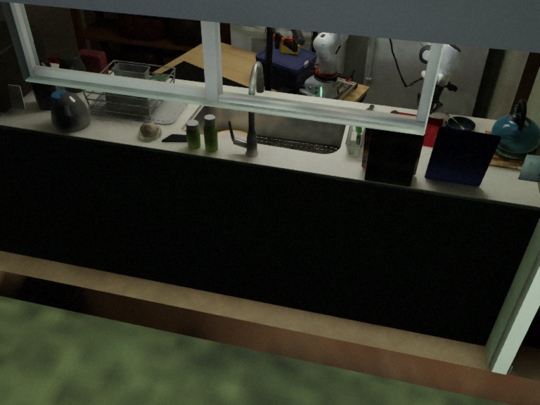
**What distance separates the dark grey rounded container at (65, 114) from the camera?**
around 8.5 feet

**From the viewpoint of this shot, is the green bottle at (210, 125) under 20 feet away? (yes/no)**
yes

**Is the camera closer to pixel (333, 239) than to the blue cutting board at (450, 152)? (yes/no)**
no

